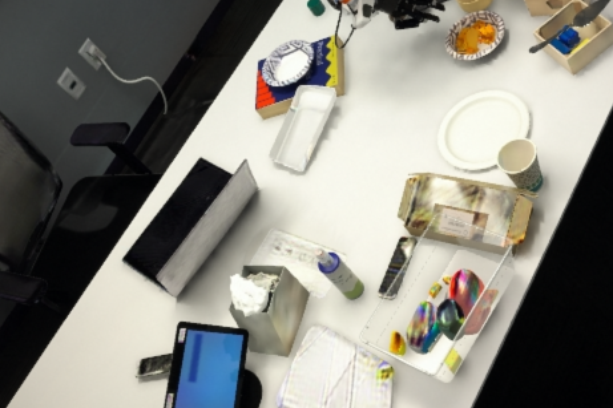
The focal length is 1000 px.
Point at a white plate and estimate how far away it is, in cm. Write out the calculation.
Position in the image: (462, 129)
Opposite edges: (448, 161), (517, 95)
Span in pixels = √((517 - 448)² + (161 - 95)²) = 95 px
Physical span ≈ 22.2 cm
Depth = focal length · physical span / span in pixels = 1000 · 22.2 / 95 = 233.7 cm
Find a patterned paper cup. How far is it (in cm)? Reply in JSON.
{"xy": [524, 165], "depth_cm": 220.6}
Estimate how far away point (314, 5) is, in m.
2.777
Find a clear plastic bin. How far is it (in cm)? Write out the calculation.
Position in the image: (446, 251)
Opposite edges: (402, 362), (483, 228)
Span in pixels = √((483 - 402)² + (362 - 228)²) = 157 px
Physical span ≈ 33.2 cm
Depth = focal length · physical span / span in pixels = 1000 · 33.2 / 157 = 211.5 cm
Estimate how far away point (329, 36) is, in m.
2.748
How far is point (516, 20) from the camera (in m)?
2.475
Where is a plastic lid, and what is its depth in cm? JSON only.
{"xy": [326, 384], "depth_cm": 217.5}
